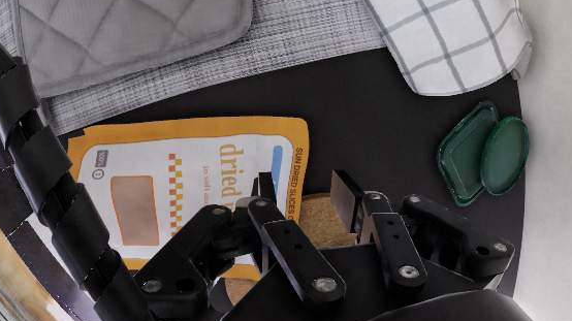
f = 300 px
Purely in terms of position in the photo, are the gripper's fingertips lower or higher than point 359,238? The gripper's fingertips are higher in the photo.
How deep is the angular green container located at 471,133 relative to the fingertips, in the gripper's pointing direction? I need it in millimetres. Ignoring sideways offset, the angular green container located at 471,133 is ahead of the fingertips along the tool axis by 60 mm.
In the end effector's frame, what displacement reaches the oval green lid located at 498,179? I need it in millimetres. The fingertips will meet the oval green lid located at 498,179 after a gripper-frame move of 237 mm to the right, 32 mm down and 54 mm forward.
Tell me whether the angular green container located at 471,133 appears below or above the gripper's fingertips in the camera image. In the camera image, the angular green container located at 471,133 is above the gripper's fingertips.
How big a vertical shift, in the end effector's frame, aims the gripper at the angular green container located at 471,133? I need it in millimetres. The gripper's vertical error to the angular green container located at 471,133, expressed in its own frame, is 17 mm up.
